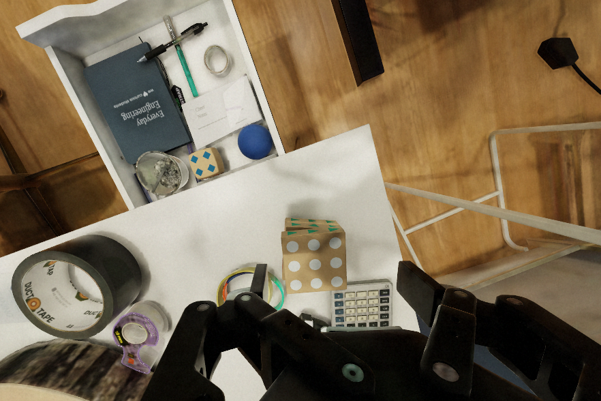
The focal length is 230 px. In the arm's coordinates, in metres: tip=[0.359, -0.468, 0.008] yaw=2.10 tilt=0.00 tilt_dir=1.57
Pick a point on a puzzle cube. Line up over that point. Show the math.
Puzzle cube: at (309, 251)
Where the gripper would land: (320, 247)
Error right in the image ≈ -0.008 m
Error up in the image ≈ -0.004 m
Image right, in the arm's axes = (cos(yaw), sin(yaw)) = (cos(2.10), sin(2.10)) = (-0.505, 0.863)
Image up, in the arm's axes = (-sin(yaw), cos(yaw)) = (-0.863, -0.505)
Move = error right × image right + error up × image up = -0.008 × (-0.505, 0.863) + (-0.004) × (-0.863, -0.505) = (0.007, -0.005) m
Goal = tip + move = (0.359, -0.468) + (0.007, -0.005) = (0.366, -0.473) m
Length of the move = √(0.007² + (-0.005)²) = 0.009 m
Lined up before moving (within 0.02 m)? 0.009 < 0.02, so yes
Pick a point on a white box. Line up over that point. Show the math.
White box: at (234, 99)
Where the gripper would land: (320, 247)
Error right in the image ≈ -0.115 m
Error up in the image ≈ 0.183 m
Image right, in the arm's axes = (cos(yaw), sin(yaw)) = (cos(2.10), sin(2.10)) = (-0.505, 0.863)
Image up, in the arm's axes = (-sin(yaw), cos(yaw)) = (-0.863, -0.505)
Move = error right × image right + error up × image up = -0.115 × (-0.505, 0.863) + 0.183 × (-0.863, -0.505) = (-0.100, -0.192) m
Goal = tip + move = (0.359, -0.468) + (-0.100, -0.192) = (0.259, -0.660) m
Length of the move = √((-0.100)² + (-0.192)²) = 0.216 m
Lined up before moving (within 0.02 m)? 0.216 ≥ 0.02, so no
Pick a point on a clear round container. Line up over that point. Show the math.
Clear round container: at (143, 168)
Where the gripper would land: (320, 247)
Error right in the image ≈ -0.296 m
Error up in the image ≈ 0.066 m
Image right, in the arm's axes = (cos(yaw), sin(yaw)) = (cos(2.10), sin(2.10)) = (-0.505, 0.863)
Image up, in the arm's axes = (-sin(yaw), cos(yaw)) = (-0.863, -0.505)
Move = error right × image right + error up × image up = -0.296 × (-0.505, 0.863) + 0.066 × (-0.863, -0.505) = (0.093, -0.289) m
Goal = tip + move = (0.359, -0.468) + (0.093, -0.289) = (0.452, -0.757) m
Length of the move = √(0.093² + (-0.289)²) = 0.304 m
Lined up before moving (within 0.02 m)? 0.304 ≥ 0.02, so no
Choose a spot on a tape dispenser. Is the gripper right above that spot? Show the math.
Tape dispenser: at (135, 347)
Where the gripper would land: (320, 247)
Error right in the image ≈ -0.205 m
Error up in the image ≈ -0.131 m
Image right, in the arm's axes = (cos(yaw), sin(yaw)) = (cos(2.10), sin(2.10)) = (-0.505, 0.863)
Image up, in the arm's axes = (-sin(yaw), cos(yaw)) = (-0.863, -0.505)
Move = error right × image right + error up × image up = -0.205 × (-0.505, 0.863) + (-0.131) × (-0.863, -0.505) = (0.217, -0.111) m
Goal = tip + move = (0.359, -0.468) + (0.217, -0.111) = (0.576, -0.579) m
Length of the move = √(0.217² + (-0.111)²) = 0.244 m
Lined up (within 0.02 m)? 0.244 ≥ 0.02, so no
